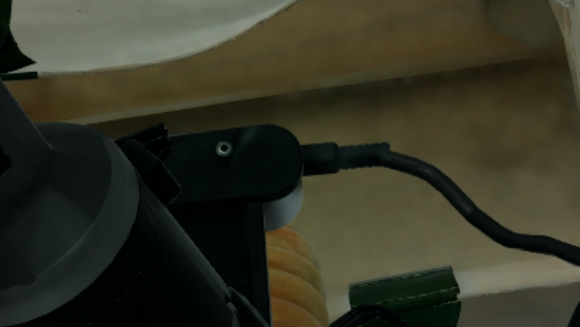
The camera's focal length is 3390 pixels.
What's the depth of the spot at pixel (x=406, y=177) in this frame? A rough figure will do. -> About 1.3 m.
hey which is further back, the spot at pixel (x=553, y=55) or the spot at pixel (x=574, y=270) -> The spot at pixel (x=553, y=55).
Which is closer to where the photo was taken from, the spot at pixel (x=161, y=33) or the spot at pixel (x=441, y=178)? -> The spot at pixel (x=441, y=178).
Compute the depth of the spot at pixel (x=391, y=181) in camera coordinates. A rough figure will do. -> About 1.3 m.
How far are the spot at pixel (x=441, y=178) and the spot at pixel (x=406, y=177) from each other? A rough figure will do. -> About 0.3 m.
